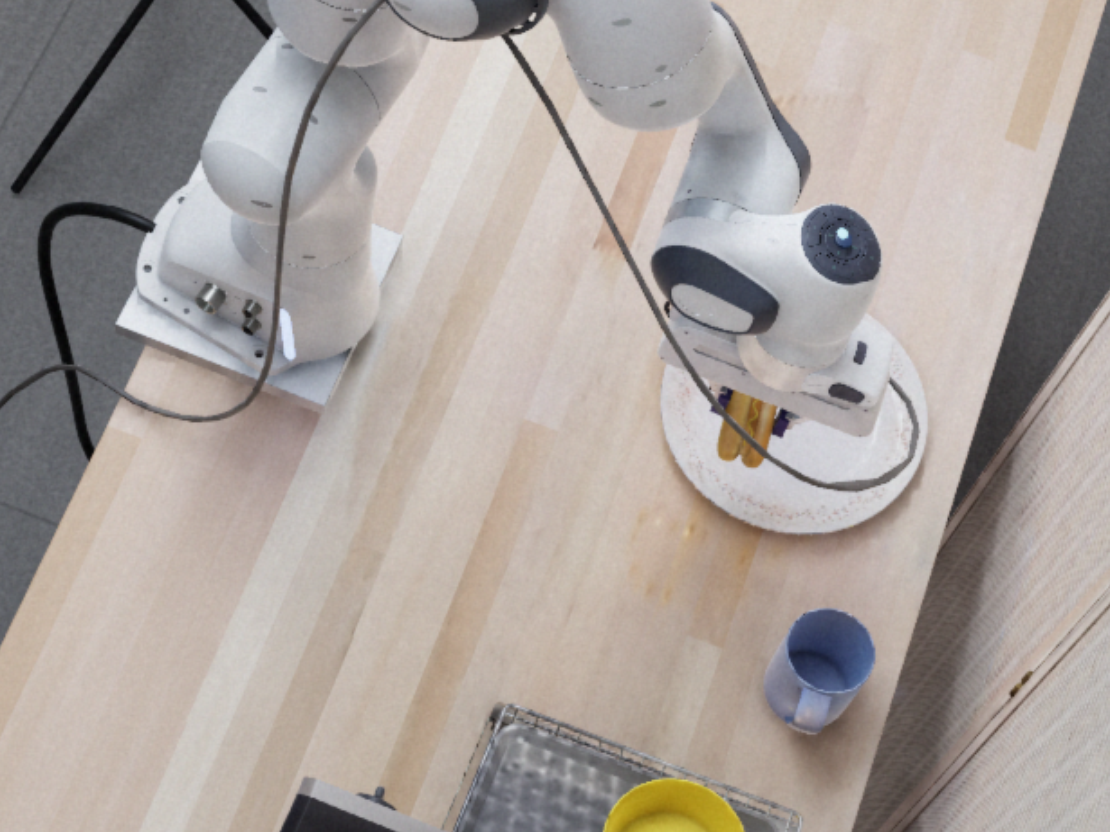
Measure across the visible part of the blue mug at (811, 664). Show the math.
Real span: about 8.0 cm
Opposite edges: (781, 642), (855, 695)
Span in pixels = sqrt((855 - 781)^2 + (695 - 642)^2) = 91 px
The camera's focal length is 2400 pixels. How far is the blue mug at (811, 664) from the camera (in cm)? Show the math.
Distance = focal length * real span / span in pixels = 2400 * 8.0 / 91 = 211.0 cm
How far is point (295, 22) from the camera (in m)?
1.776
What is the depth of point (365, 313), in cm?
221.7
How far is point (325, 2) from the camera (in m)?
1.736
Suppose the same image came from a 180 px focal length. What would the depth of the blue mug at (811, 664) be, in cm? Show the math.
Distance = focal length * real span / span in pixels = 180 * 8.0 / 91 = 15.8 cm
